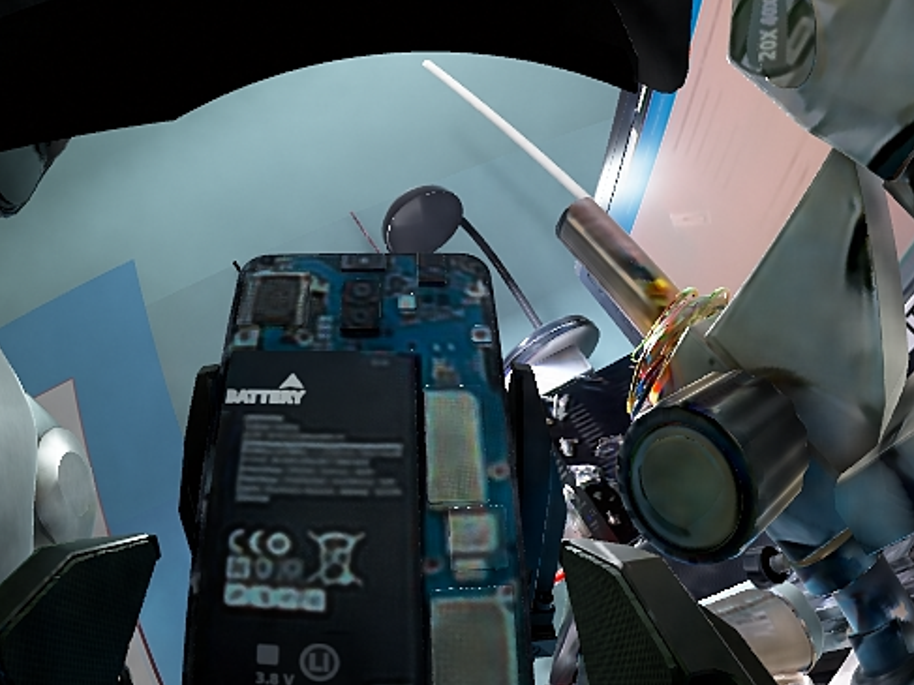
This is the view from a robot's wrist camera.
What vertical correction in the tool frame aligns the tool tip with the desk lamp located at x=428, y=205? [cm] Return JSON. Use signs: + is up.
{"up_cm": 9.2}
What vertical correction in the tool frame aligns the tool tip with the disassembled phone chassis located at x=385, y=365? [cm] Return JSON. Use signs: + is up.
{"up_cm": 3.1}
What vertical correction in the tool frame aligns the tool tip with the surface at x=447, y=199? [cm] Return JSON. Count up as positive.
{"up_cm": 9.7}
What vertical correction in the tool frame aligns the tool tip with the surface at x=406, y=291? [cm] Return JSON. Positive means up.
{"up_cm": 4.7}
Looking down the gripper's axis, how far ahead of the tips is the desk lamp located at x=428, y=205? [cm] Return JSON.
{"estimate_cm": 40.2}
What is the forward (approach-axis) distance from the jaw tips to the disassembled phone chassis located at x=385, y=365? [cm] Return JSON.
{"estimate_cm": 4.1}
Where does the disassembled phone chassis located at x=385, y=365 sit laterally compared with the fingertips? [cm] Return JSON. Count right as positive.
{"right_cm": 0.4}
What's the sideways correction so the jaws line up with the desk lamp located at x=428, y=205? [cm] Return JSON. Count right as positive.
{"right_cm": 2.5}
